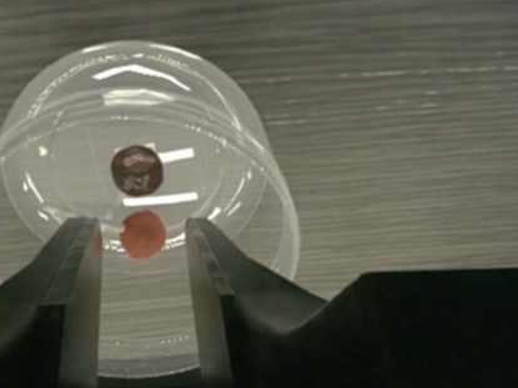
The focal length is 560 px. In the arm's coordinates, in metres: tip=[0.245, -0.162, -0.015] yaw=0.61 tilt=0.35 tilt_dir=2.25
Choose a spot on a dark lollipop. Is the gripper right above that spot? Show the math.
Dark lollipop: at (131, 168)
Spot straight below the gripper: (142, 175)
Offset right in the picture ~ -0.003 m
Offset up in the picture ~ 0.002 m
Picture right, in the arm's axes = (cos(yaw), sin(yaw)) = (cos(0.61), sin(0.61)) = (0.820, 0.573)
Picture up, in the arm's axes = (-sin(yaw), cos(yaw)) = (-0.573, 0.820)
Move = offset right * picture right + offset up * picture up = -0.003 * (0.820, 0.573) + 0.002 * (-0.573, 0.820) = (-0.004, 0.000) m
Target = tip + move = (0.245, -0.162) + (-0.004, 0.000) = (0.241, -0.162) m
Distance to move = sqrt((-0.004)**2 + 0.000**2) = 0.004 m
Lined up (within 0.02 m)? 0.004 < 0.02, so yes
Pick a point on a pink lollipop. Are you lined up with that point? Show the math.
Pink lollipop: at (137, 229)
Spot straight below the gripper: (142, 175)
Offset right in the picture ~ -0.003 m
Offset up in the picture ~ -0.020 m
Picture right, in the arm's axes = (cos(yaw), sin(yaw)) = (cos(0.61), sin(0.61)) = (0.820, 0.573)
Picture up, in the arm's axes = (-sin(yaw), cos(yaw)) = (-0.573, 0.820)
Move = offset right * picture right + offset up * picture up = -0.003 * (0.820, 0.573) + (-0.020) * (-0.573, 0.820) = (0.009, -0.018) m
Target = tip + move = (0.245, -0.162) + (0.009, -0.018) = (0.254, -0.180) m
Distance to move = sqrt(0.009**2 + (-0.018)**2) = 0.02012 m
Lined up (within 0.02 m)? 0.02012 >= 0.02, so no
